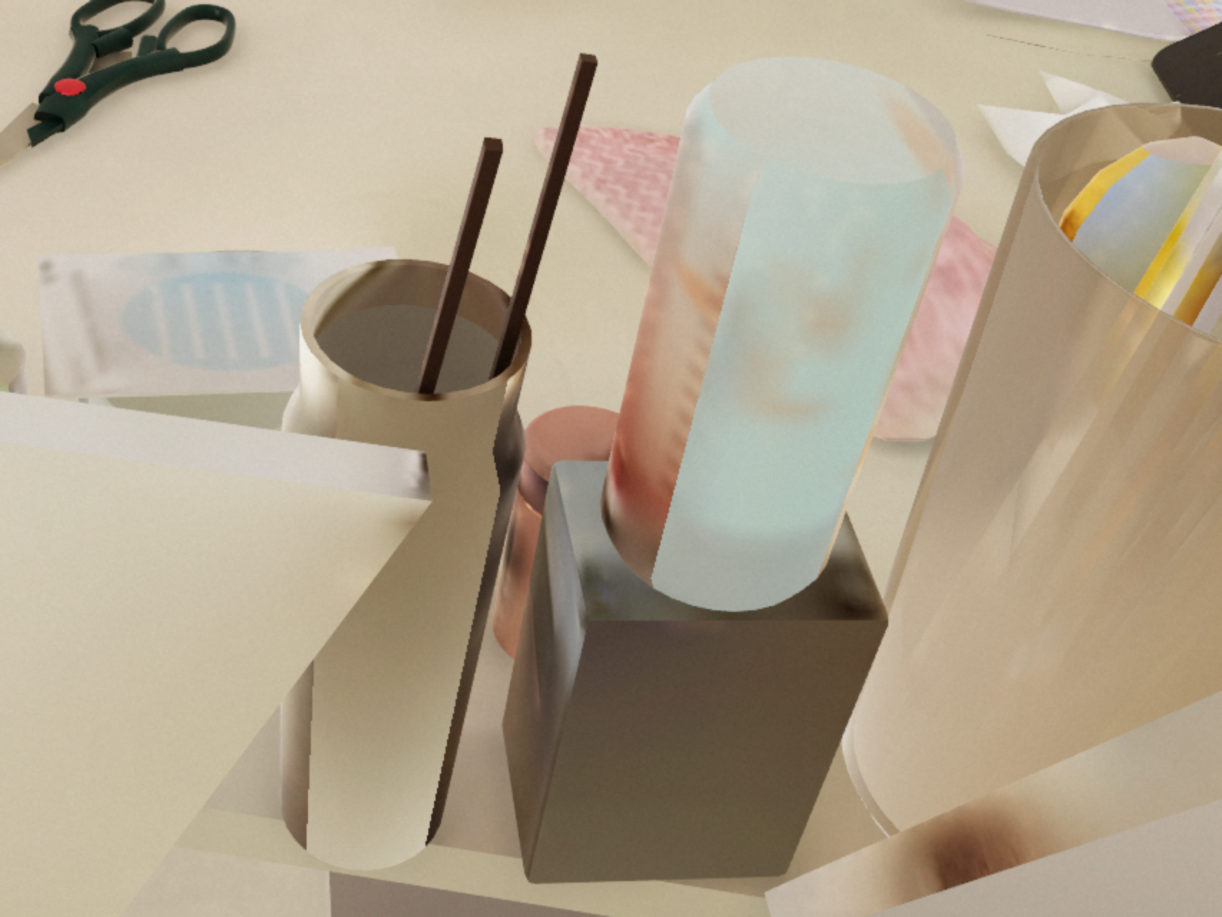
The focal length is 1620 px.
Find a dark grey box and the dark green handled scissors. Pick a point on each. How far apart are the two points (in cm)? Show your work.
Dark grey box: pixel (615, 688), depth ≈ 42.2 cm
Dark green handled scissors: pixel (99, 60), depth ≈ 81.2 cm
Difference in the image plane ≈ 34.5 cm
Depth difference = 81.2 - 42.2 = 39.0 cm
Distance = √(difference in the image plane² + depth difference²) = √(34.5² + 39.0²) = 52.1 cm
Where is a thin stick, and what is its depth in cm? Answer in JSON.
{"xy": [480, 184], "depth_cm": 30.9}
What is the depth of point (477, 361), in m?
0.41
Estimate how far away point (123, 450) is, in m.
0.30
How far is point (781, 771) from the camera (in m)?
0.45
